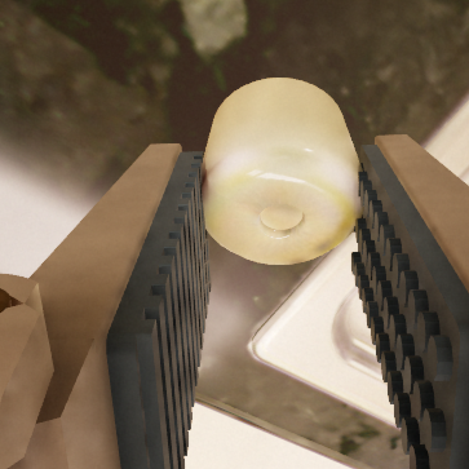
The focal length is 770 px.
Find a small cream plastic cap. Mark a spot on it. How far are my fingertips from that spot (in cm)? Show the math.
Where the fingertips would meet: at (279, 221), depth: about 10.1 cm
Small cream plastic cap: at (260, 211), depth: about 9.5 cm
Forward = object depth - fingertip depth = 9.5 - 10.1 = -0.6 cm
Right of the fingertips: about -0.3 cm
Down from the fingertips: about -0.1 cm
Total distance = sqrt(forward^2 + right^2 + down^2) = sqrt((-0.6)^2 + (-0.3)^2 + (-0.1)^2) = 0.7 cm
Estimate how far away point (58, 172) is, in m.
0.273
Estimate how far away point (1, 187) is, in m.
0.272
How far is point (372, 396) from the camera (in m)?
0.377
